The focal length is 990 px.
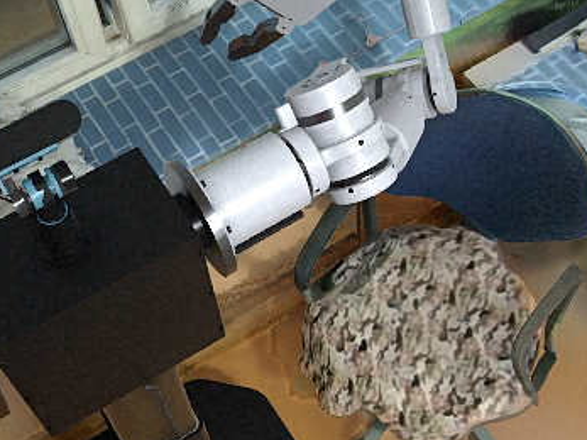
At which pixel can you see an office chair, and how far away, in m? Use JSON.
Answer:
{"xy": [449, 312], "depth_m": 2.247}

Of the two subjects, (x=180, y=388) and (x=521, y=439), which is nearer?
(x=180, y=388)

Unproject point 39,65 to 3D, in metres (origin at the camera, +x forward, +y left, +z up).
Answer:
(1.993, 0.518, 0.316)

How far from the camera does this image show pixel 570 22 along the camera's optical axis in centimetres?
230.9

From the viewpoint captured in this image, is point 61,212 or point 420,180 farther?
point 420,180

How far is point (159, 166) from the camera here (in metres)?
1.961

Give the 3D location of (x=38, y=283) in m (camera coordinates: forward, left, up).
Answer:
(1.183, 0.308, -0.077)

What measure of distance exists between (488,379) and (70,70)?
109.8cm

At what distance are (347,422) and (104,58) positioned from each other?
1.080 meters

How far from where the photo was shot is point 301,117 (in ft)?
4.412

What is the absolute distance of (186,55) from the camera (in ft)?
6.923

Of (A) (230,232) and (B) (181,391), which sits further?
(B) (181,391)

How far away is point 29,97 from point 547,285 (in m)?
1.430

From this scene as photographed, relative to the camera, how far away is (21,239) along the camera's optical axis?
47.95 inches

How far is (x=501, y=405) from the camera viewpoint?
2.114 meters

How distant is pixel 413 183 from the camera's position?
2.147 metres

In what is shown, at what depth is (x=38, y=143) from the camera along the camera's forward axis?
1.093 meters

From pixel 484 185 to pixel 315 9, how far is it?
1.958ft
